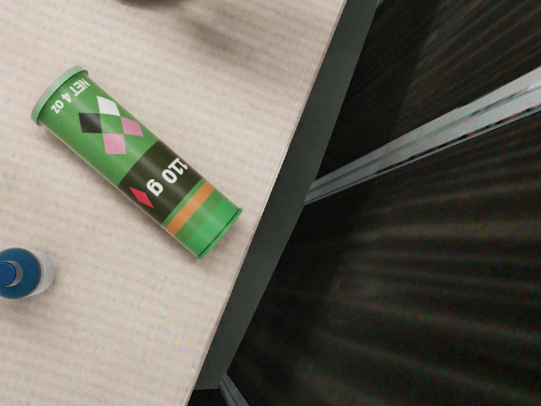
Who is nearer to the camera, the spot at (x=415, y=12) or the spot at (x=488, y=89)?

The spot at (x=488, y=89)

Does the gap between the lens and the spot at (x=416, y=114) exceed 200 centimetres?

No

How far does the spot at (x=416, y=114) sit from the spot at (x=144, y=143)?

46.5 centimetres

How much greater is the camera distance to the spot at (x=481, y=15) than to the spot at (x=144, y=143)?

22.3 centimetres

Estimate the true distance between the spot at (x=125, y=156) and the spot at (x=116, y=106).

5.2 centimetres

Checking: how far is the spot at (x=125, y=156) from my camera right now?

57.5 centimetres

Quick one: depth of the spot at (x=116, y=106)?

59.0 centimetres

